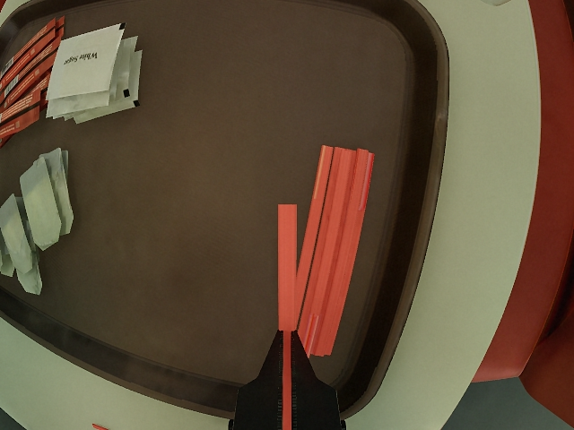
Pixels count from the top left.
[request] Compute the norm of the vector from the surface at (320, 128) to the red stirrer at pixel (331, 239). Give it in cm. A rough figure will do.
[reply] Looks like 6 cm.
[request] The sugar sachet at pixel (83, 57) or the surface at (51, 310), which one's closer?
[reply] I'd say the sugar sachet at pixel (83, 57).
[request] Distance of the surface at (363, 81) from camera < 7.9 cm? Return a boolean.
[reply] False
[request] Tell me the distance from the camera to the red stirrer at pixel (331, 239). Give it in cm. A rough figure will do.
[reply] Maybe 15 cm.
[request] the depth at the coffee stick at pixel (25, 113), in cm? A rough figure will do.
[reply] Around 13 cm.
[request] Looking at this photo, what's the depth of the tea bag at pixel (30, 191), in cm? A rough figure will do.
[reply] Depth: 14 cm.
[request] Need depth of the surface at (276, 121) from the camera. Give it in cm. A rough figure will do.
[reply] Close to 15 cm.
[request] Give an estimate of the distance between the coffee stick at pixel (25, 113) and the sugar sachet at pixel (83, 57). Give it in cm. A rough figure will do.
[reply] 9 cm
